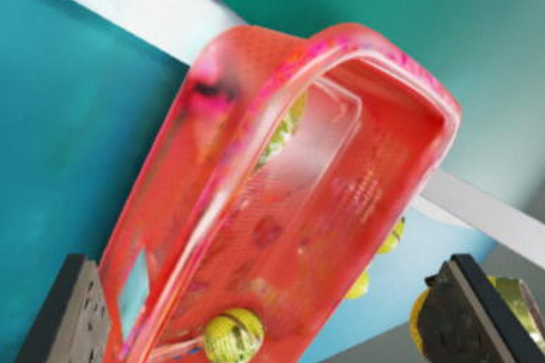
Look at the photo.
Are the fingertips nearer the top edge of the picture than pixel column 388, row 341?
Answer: yes
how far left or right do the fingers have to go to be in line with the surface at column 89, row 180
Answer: left 8.8 centimeters
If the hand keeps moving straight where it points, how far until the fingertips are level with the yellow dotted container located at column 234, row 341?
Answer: 17.2 centimeters
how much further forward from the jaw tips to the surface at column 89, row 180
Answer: 13.1 centimeters
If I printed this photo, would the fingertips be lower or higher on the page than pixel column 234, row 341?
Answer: higher
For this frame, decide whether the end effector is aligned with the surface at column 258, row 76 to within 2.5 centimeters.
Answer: yes
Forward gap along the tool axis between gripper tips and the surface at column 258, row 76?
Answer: 11.6 centimeters
